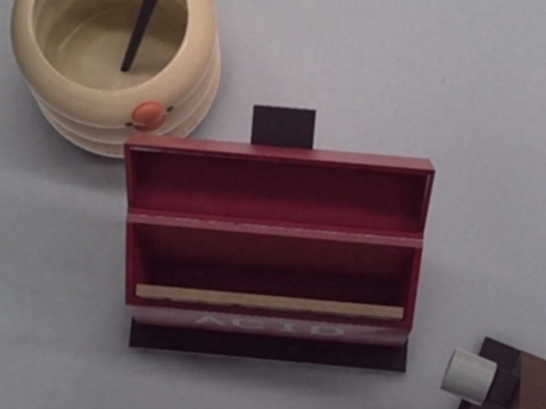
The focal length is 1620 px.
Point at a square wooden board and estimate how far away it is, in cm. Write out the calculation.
Location: (217, 297)
Edges: (136, 290), (402, 314)
Size in pixels = √((402 − 136)² + (314 − 290)²) = 267 px
True size ≈ 12.6 cm
Distance from the camera = focal length × true size ÷ size in pixels = 1620 × 12.6 ÷ 267 = 76.4 cm
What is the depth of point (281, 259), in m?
0.832
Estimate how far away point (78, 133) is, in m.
0.844
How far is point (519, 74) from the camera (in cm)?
90.0
